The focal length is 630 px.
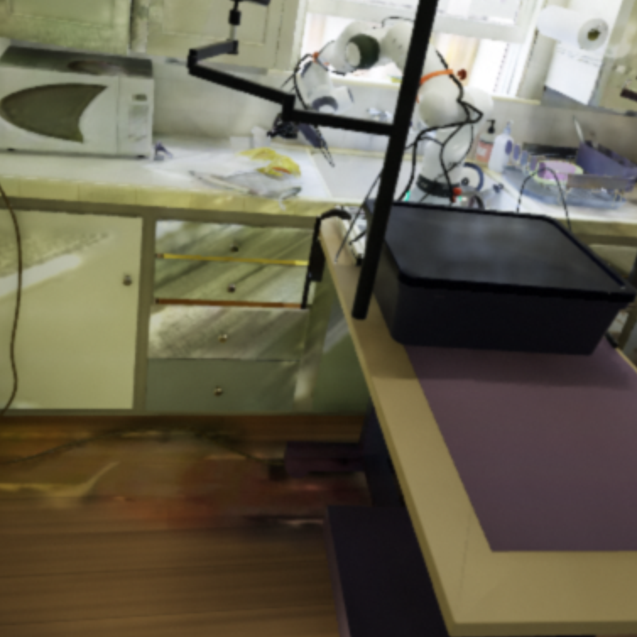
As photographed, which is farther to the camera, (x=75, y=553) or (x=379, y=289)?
(x=75, y=553)

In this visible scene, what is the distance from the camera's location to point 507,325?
1.322 metres

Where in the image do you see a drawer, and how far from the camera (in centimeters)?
(185, 244), 190.8 centimeters

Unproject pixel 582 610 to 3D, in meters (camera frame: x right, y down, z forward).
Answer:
(0.335, 0.362, 0.899)

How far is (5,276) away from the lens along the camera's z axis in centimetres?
187.1

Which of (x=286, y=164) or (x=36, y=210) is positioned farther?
(x=286, y=164)

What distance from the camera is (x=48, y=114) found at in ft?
5.973

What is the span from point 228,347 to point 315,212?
0.549 m

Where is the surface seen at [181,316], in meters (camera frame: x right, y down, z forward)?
(-0.437, -0.016, 2.039)

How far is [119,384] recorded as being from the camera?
7.129ft

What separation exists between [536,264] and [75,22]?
1406 millimetres

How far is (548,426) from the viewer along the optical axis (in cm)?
119.4

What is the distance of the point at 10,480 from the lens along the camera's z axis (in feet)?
6.763

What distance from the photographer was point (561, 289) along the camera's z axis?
1268mm

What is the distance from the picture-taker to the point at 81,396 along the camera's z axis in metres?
2.174

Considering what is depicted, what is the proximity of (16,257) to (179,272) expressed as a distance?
0.475 meters

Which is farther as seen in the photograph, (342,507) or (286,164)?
(286,164)

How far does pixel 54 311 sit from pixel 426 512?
4.639 ft
